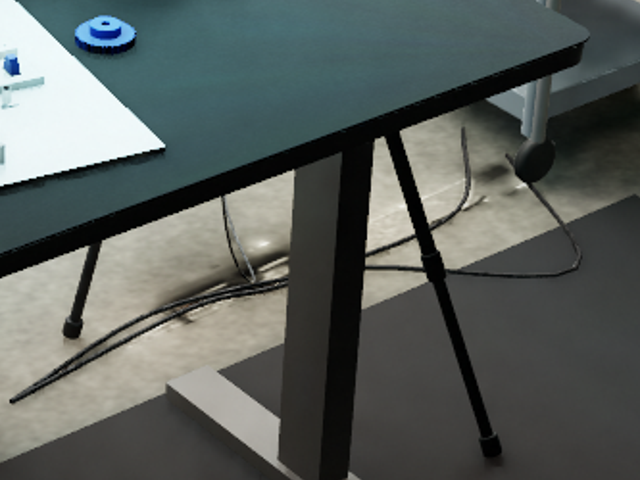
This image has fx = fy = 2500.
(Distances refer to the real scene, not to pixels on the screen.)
Operator: Estimate the distance that separates the spot at 31,4 and the spot at 343,158.
Robot: 0.43 m
Operator: How big is the depth gap between the spot at 437,354 and the spot at 31,4?
Robot: 0.81 m
Operator: In this picture, how far from the camera is the spot at 514,386?
Robot: 3.37 m
Operator: From this vantage point, how far off is the spot at 72,179?
Robot: 2.32 m
